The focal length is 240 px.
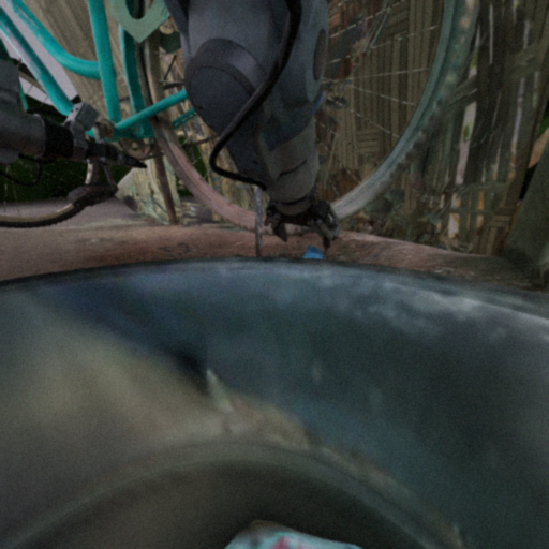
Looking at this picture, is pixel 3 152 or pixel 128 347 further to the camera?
pixel 3 152

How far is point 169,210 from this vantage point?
122.6cm

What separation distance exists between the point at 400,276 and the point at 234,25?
172 mm

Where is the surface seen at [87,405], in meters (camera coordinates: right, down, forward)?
(-0.112, 0.079, 0.143)

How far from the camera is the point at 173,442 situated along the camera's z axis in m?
0.157

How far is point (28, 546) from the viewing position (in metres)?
0.121

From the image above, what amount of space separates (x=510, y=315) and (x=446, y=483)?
0.088 m

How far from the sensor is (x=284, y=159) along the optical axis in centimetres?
21.9

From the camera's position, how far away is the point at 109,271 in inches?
6.09

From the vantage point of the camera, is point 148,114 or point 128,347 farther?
point 148,114

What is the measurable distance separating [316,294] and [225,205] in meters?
0.500

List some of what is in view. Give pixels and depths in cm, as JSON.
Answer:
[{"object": "turquoise bicycle", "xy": [146, 26], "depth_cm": 45.8}]

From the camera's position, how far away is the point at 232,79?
0.140 m

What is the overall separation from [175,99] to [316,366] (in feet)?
1.882

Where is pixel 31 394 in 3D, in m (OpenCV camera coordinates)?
(-0.134, 0.066, 0.132)

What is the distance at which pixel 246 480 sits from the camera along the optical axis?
0.150 metres

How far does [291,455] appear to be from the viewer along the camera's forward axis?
155 millimetres

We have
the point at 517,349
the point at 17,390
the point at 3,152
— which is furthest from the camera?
the point at 3,152
